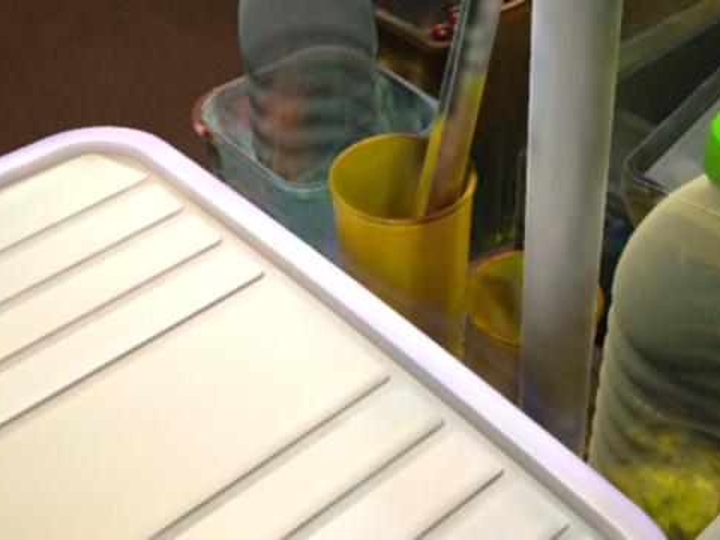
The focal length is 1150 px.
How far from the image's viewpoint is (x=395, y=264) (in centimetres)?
47.9

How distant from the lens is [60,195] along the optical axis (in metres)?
0.53

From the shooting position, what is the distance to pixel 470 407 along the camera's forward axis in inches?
16.31

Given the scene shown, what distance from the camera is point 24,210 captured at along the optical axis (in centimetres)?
51.9

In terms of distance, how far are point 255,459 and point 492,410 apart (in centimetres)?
8.6

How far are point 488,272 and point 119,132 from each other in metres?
0.19

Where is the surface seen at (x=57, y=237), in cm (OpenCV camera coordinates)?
(-13.2, -1.4, 50.4)

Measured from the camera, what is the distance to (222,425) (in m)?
0.42

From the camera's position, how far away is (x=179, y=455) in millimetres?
410

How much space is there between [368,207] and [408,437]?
14.5cm

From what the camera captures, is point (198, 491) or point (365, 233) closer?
point (198, 491)

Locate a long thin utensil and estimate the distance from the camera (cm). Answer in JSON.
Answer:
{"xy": [446, 192], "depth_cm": 48.8}

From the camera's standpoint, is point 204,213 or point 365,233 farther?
point 204,213

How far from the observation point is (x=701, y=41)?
1.937ft

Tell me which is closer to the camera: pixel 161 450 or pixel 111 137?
pixel 161 450

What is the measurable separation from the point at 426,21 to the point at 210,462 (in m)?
0.37

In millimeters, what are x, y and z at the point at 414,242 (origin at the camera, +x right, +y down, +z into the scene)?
(23, -11, 470)

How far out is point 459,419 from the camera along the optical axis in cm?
41.9
